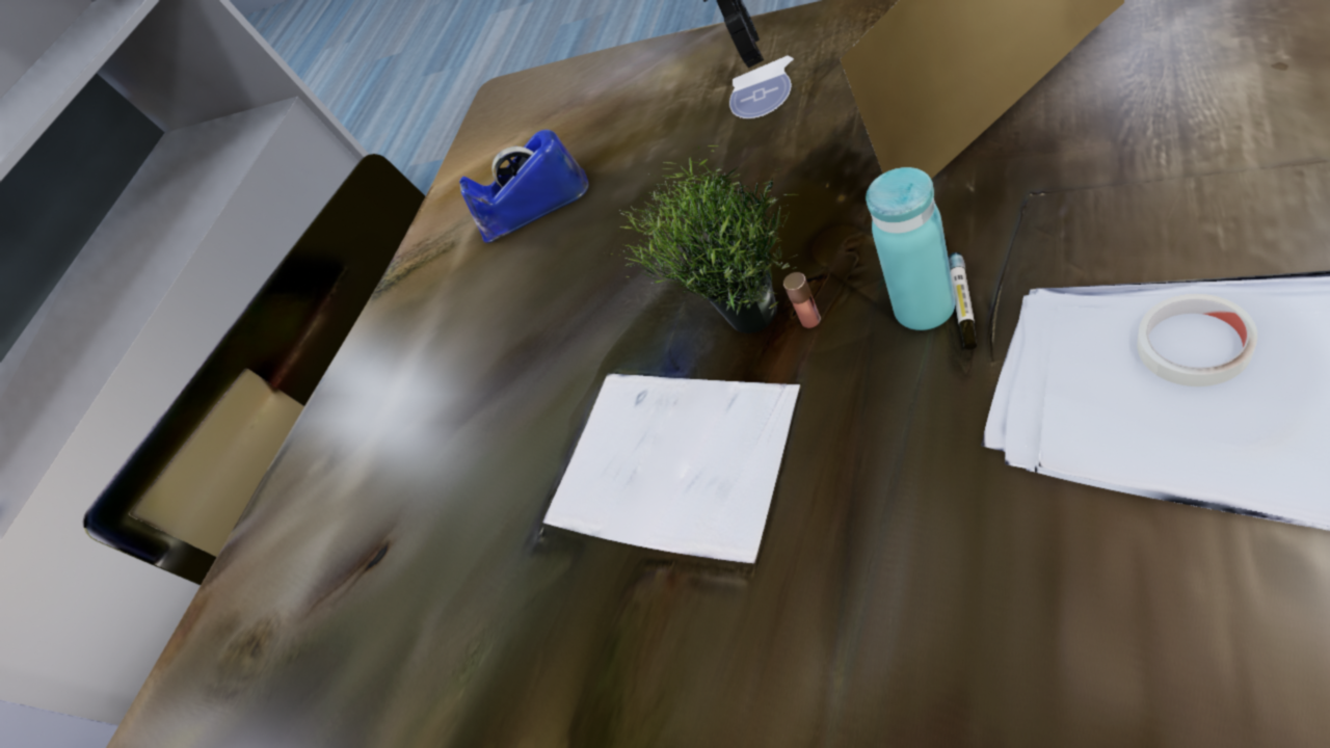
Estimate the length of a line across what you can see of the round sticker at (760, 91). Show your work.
Physical size ≈ 10.4 cm
Edge pixels: (729, 105), (789, 79)
Size in pixels = sqrt((789 - 729)^2 + (105 - 79)^2) = 65 px
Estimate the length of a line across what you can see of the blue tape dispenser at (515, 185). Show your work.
Physical size ≈ 19.4 cm
Edge pixels: (469, 209), (573, 157)
Size in pixels = sqrt((573 - 469)^2 + (209 - 157)^2) = 116 px
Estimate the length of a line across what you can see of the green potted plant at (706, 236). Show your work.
Physical size ≈ 16.7 cm
Edge pixels: (643, 214), (781, 263)
Size in pixels = sqrt((781 - 643)^2 + (263 - 214)^2) = 146 px
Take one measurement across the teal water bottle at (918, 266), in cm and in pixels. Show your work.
Physical size ≈ 6.7 cm
Edge pixels: (884, 276), (947, 259)
Size in pixels = sqrt((947 - 884)^2 + (276 - 259)^2) = 65 px
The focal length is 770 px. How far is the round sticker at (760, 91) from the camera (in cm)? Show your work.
Distance = focal length * physical size / size in pixels = 770 * 10.4 / 65 = 123.2 cm
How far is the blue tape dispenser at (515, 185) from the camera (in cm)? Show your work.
Distance = focal length * physical size / size in pixels = 770 * 19.4 / 116 = 128.8 cm
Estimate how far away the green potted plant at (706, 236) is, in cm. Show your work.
Distance = focal length * physical size / size in pixels = 770 * 16.7 / 146 = 88.1 cm
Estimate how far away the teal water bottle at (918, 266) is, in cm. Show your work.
Distance = focal length * physical size / size in pixels = 770 * 6.7 / 65 = 79.4 cm
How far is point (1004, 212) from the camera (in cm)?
94.0
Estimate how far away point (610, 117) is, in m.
1.40
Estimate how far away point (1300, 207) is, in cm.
79.6
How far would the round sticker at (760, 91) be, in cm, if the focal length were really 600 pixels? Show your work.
Distance = focal length * physical size / size in pixels = 600 * 10.4 / 65 = 96.0 cm
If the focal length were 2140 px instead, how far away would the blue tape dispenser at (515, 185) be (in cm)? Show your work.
Distance = focal length * physical size / size in pixels = 2140 * 19.4 / 116 = 357.9 cm
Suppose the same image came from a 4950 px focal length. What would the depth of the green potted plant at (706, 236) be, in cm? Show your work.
Distance = focal length * physical size / size in pixels = 4950 * 16.7 / 146 = 566.2 cm
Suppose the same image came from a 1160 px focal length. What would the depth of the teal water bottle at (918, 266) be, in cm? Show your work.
Distance = focal length * physical size / size in pixels = 1160 * 6.7 / 65 = 119.6 cm
